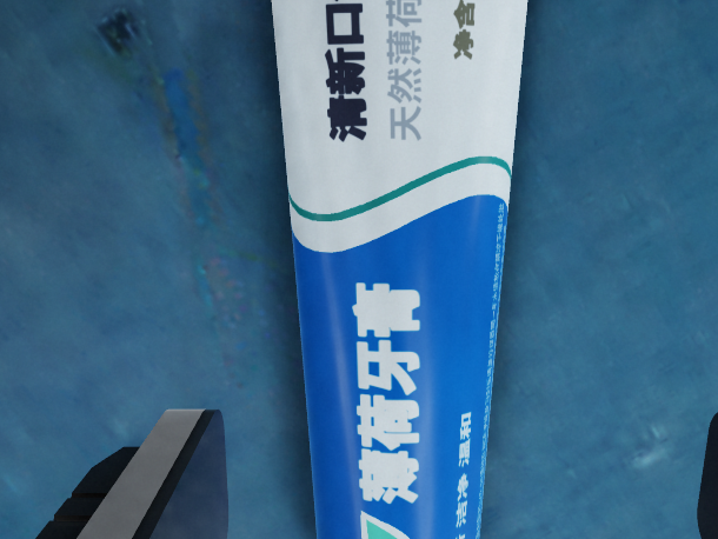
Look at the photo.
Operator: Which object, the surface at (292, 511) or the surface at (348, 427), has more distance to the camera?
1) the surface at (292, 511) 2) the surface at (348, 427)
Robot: 1
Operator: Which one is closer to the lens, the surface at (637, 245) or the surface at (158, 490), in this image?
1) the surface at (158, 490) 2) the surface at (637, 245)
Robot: 1
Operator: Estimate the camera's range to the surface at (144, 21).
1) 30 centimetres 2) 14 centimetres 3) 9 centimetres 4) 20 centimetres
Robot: 2
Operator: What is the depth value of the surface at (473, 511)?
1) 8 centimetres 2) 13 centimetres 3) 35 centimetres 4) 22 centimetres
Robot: 2
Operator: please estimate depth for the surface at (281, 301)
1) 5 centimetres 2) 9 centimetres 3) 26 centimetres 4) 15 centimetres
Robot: 4
